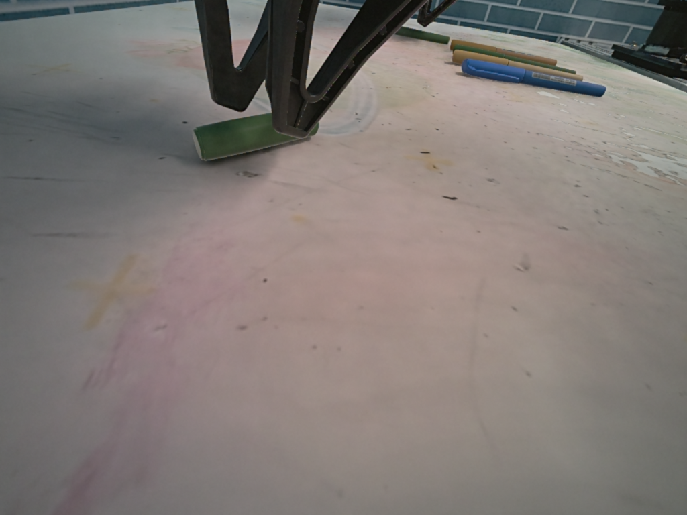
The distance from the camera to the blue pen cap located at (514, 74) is 32.6 centimetres.
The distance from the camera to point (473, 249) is 11.1 centimetres.
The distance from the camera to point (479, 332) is 8.4 centimetres.
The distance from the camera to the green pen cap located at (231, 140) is 13.0 centimetres.
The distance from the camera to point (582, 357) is 8.2 centimetres.
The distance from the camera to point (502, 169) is 16.5 centimetres.
